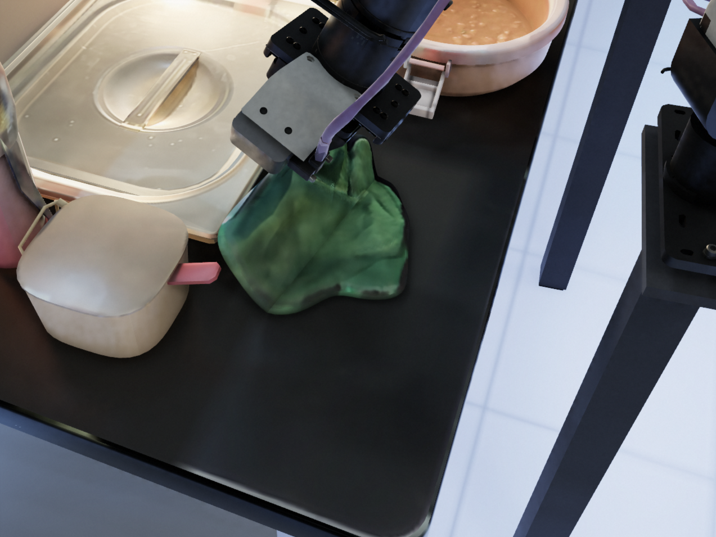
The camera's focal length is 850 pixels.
<question>Of the covered tray near (108, 183) and the beige lidded container near (152, 318), which lies nearer to the camera? Format: JSON</question>
<answer>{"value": "beige lidded container"}</answer>
<question>Determine the distance from the covered tray near (108, 183) to the surface at (325, 349). [millimeters] Format: JSON</question>
<answer>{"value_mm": 241}</answer>
<question>I need to know if the surface at (380, 280) is closer than 1000 mm to the camera. Format: JSON</question>
<answer>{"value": true}</answer>
